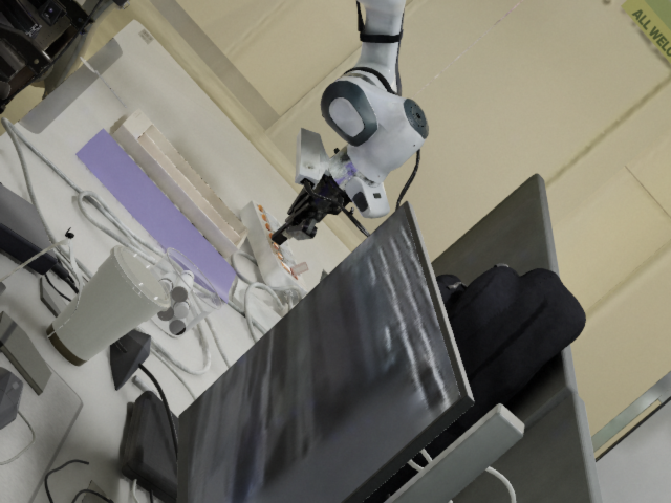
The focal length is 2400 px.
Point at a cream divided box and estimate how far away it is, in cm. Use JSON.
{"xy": [220, 233], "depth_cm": 394.1}
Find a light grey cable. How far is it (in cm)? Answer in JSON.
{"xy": [8, 128], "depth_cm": 336.4}
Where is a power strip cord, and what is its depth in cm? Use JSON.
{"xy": [258, 286], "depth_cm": 385.6}
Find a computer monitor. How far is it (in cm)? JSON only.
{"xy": [377, 361], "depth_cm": 247.1}
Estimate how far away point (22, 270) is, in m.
3.044
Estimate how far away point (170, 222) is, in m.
3.820
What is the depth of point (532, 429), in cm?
324.1
